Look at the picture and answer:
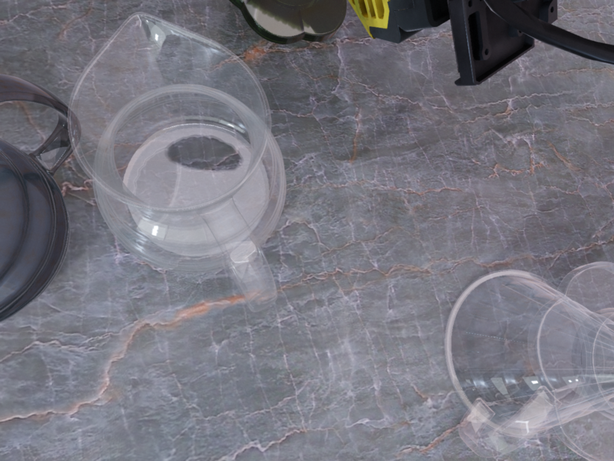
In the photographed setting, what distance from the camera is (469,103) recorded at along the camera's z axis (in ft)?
0.962

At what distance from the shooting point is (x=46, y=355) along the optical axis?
0.213 m

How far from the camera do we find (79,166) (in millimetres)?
237

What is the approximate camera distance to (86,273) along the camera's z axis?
22.5cm

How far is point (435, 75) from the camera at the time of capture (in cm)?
29.3

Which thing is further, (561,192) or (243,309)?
(561,192)

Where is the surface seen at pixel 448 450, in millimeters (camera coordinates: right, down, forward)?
(87, 135, 238)

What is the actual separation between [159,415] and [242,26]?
257 millimetres

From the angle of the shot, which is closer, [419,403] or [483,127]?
[419,403]

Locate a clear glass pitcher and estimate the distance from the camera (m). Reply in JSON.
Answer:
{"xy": [188, 182], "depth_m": 0.241}

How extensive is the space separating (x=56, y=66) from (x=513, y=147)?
32.1 centimetres

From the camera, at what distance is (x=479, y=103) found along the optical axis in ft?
0.967

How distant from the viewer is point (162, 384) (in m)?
0.220

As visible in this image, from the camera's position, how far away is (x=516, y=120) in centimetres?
29.7

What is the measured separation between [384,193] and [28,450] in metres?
0.252

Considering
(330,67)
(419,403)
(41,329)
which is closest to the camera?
(41,329)

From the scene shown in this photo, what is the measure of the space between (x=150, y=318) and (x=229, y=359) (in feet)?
0.170

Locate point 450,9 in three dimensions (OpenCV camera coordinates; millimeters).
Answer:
(54, -84, 147)
